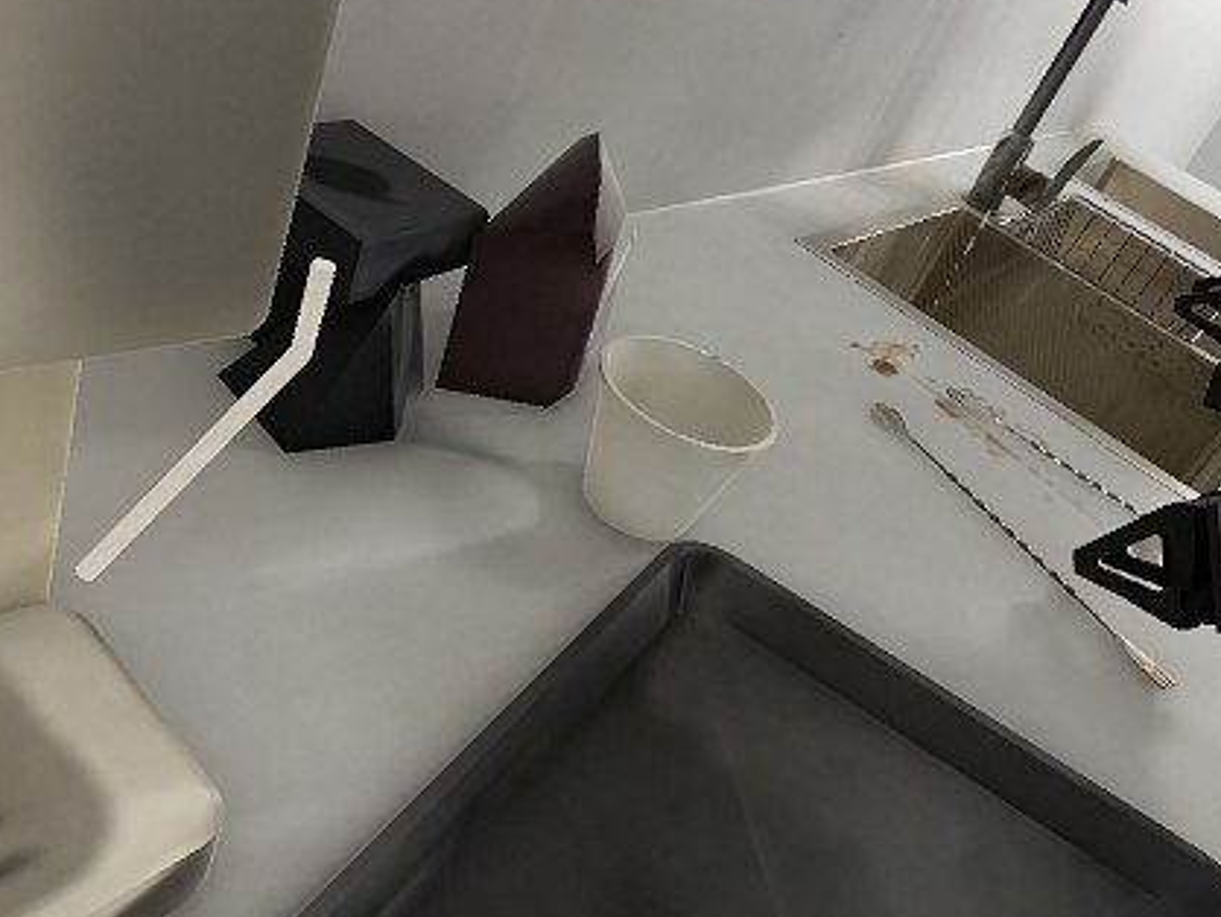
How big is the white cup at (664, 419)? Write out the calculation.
Real size ≈ 10.2 cm
Edge pixels: (585, 499), (724, 360)
Apparent size = sqrt((724 - 585)^2 + (499 - 360)^2) = 197 px
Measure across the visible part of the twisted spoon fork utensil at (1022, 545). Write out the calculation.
Real size ≈ 26.3 cm
Edge pixels: (877, 403), (1169, 688)
Apparent size = sqrt((1169 - 877)^2 + (688 - 403)^2) = 408 px
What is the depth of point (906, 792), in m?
0.491
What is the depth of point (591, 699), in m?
0.457
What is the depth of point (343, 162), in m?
0.533
